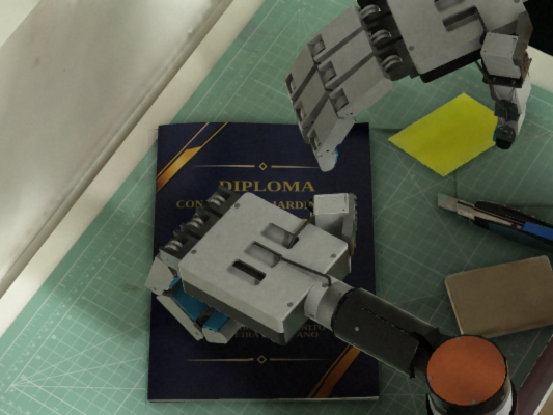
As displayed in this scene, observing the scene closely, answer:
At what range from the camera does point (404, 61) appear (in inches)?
67.27

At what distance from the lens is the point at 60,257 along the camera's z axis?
1863 millimetres

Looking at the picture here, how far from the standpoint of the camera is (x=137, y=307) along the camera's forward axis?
1827 mm

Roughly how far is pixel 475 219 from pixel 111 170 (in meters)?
0.379

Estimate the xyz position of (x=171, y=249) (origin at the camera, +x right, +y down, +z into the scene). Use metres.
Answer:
(-0.092, 0.037, 1.625)

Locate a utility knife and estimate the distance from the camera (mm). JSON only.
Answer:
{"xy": [527, 228], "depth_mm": 1838}

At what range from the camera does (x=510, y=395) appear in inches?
60.64

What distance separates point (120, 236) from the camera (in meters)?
1.870

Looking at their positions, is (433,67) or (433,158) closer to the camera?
(433,67)

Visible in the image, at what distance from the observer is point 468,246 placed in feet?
6.076

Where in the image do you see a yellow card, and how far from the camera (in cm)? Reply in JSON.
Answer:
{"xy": [432, 142], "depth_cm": 191.3}

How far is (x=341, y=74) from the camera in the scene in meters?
1.747

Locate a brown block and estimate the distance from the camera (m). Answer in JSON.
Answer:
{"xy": [478, 291], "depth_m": 1.811}

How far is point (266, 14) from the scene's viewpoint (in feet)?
6.589

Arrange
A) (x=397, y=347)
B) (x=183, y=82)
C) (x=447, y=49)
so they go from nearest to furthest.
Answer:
(x=397, y=347), (x=447, y=49), (x=183, y=82)

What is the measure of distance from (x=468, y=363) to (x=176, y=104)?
1.841 feet

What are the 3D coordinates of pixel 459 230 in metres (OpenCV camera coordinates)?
(0.184, 0.023, 1.861)

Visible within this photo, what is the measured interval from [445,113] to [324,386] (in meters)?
0.339

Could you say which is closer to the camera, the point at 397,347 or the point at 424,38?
the point at 397,347

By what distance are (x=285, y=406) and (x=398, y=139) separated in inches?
12.68
